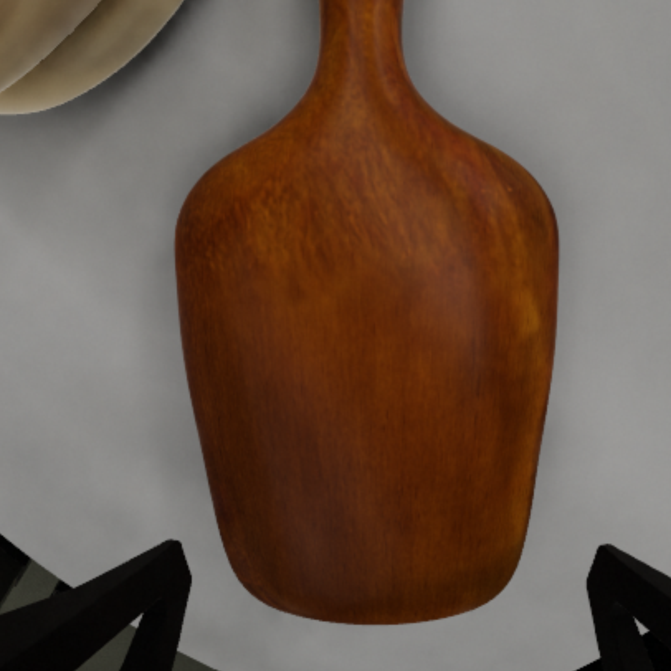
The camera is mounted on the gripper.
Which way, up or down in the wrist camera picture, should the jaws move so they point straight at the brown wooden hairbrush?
Up.
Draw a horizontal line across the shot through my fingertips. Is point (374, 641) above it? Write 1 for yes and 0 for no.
0.
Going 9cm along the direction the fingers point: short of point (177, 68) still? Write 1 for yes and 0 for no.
0
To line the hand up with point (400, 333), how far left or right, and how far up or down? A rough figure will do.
Right: 0cm, up: 6cm.
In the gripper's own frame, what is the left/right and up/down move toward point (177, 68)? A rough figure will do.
Left: 6cm, up: 12cm.
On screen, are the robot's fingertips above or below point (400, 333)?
Below.
